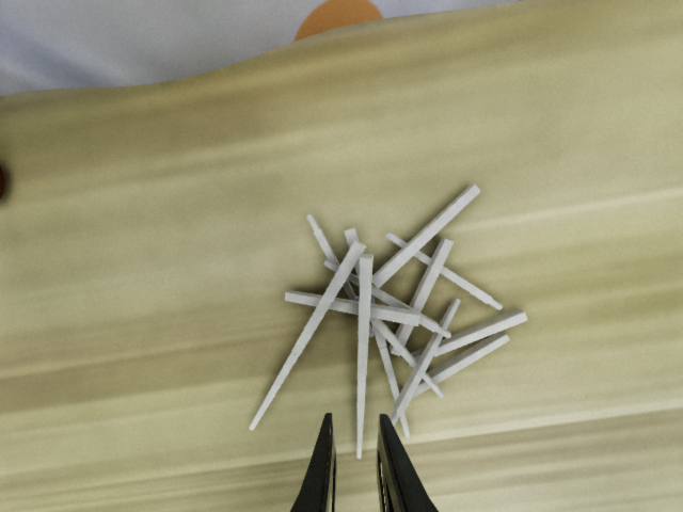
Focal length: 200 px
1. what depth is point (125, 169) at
0.126 m
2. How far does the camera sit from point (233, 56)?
0.111 m
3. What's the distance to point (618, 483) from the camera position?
0.169 m
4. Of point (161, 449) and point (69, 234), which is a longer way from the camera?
point (161, 449)
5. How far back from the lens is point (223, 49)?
0.106 m
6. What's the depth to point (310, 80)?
0.117 m
